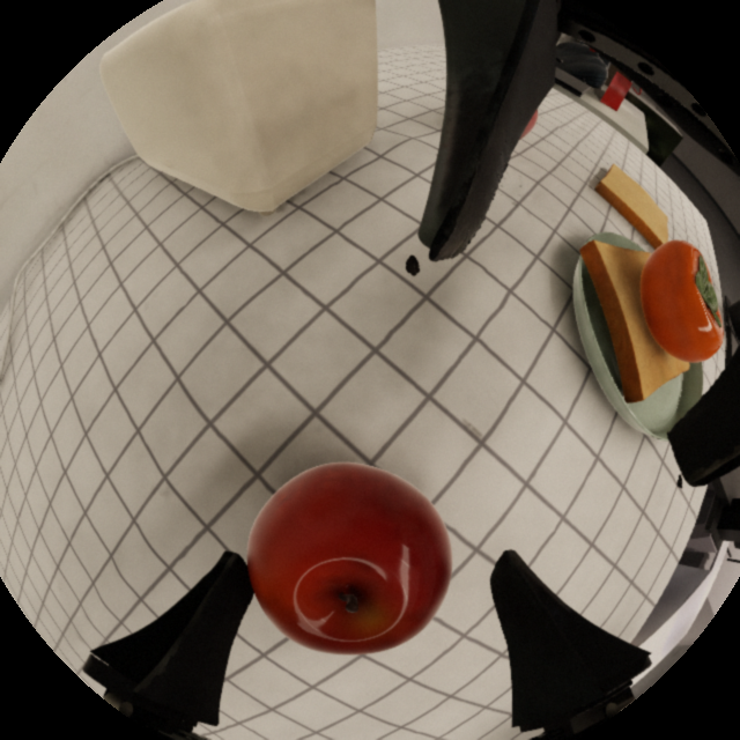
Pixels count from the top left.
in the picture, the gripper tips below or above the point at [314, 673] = above
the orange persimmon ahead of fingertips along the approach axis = 5 cm
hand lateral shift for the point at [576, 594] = right by 14 cm
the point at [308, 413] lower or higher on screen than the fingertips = higher
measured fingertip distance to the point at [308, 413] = 9 cm
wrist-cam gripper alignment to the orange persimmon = right by 18 cm, up by 11 cm
